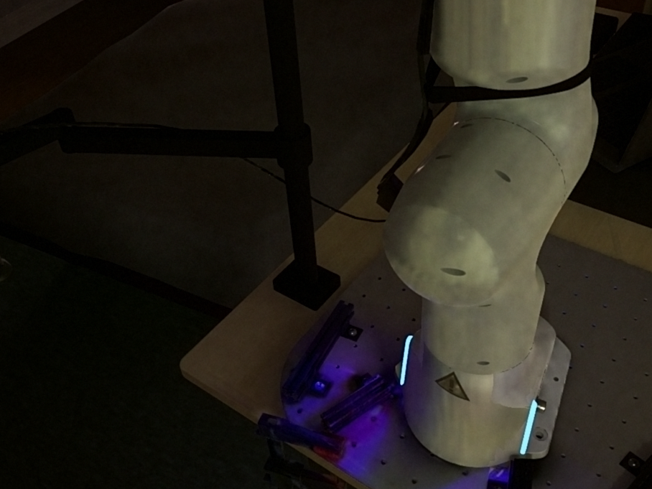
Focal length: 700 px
### How far does the point at x=301, y=207 lie from the point of view of this shot? No need to be exact. Tell me briefly.
Looks like 0.8 m.

### Could you work out the distance between the point at x=37, y=196 and the point at x=117, y=233? No need to be exact. Tell me briefly.
About 0.3 m, straight-line.

### Range to the point at x=279, y=158? No need to be exact. Tell me briefly.
The camera is 0.8 m from the point at x=279, y=158.

### Estimate, in the real 3D scene, the distance from the point at x=118, y=277 to the point at x=270, y=227. No need to be exact. Tell me briefly.
Around 0.6 m, point to point.

### Report the depth value at the point at x=270, y=227. No need to be exact. Tell me briefly.
Close to 1.7 m.

### how far is it the point at x=301, y=207 to the point at x=53, y=172
No need to be exact. Tell me briefly.
It comes to 1.3 m.

